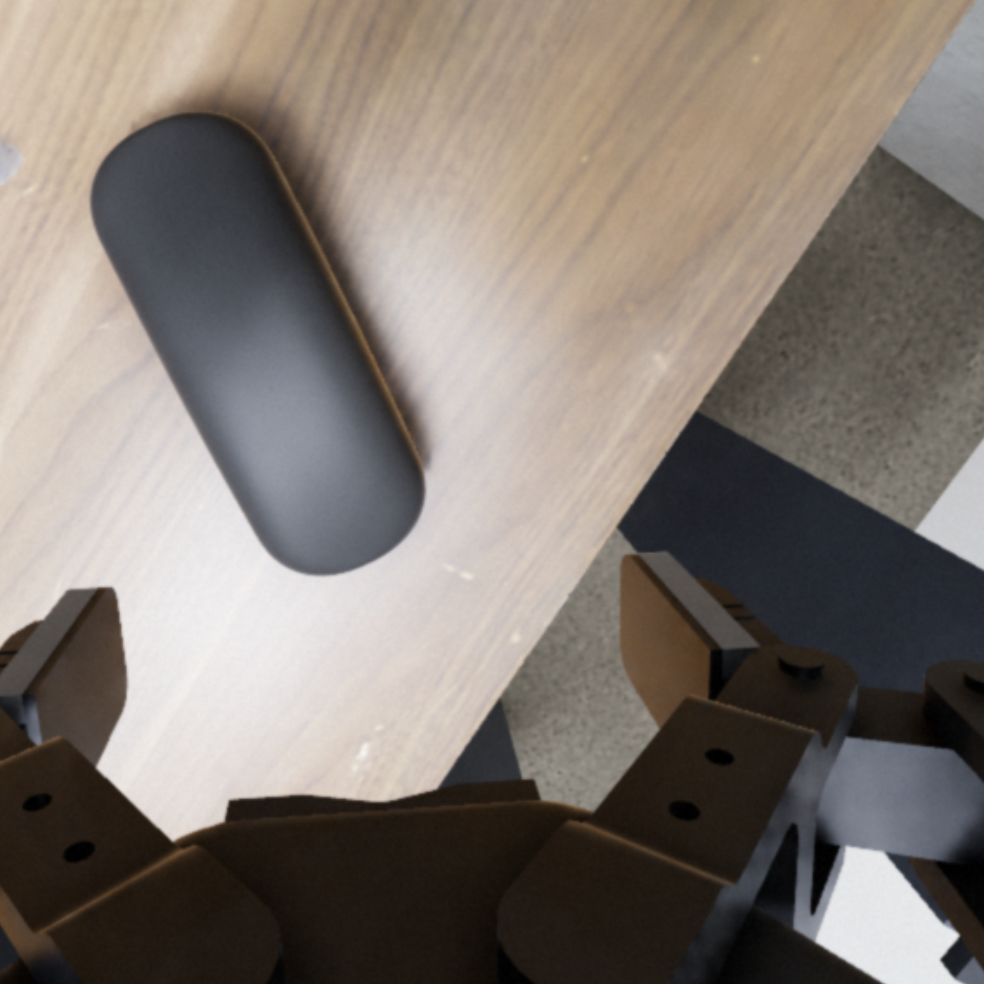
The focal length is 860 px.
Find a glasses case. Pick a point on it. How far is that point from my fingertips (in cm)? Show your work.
Where the fingertips would meet: at (372, 609), depth ≈ 15.3 cm
Glasses case: at (217, 283), depth ≈ 26.7 cm
Forward = object depth − fingertip depth = 26.7 − 15.3 = 11.4 cm
Right of the fingertips ≈ -4.9 cm
Down from the fingertips ≈ -7.6 cm
Total distance = √(forward² + right² + down²) = √(11.4² + (-4.9)² + (-7.6)²) = 14.6 cm
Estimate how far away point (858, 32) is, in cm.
29.1
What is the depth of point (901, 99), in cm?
29.6
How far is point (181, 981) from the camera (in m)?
0.06
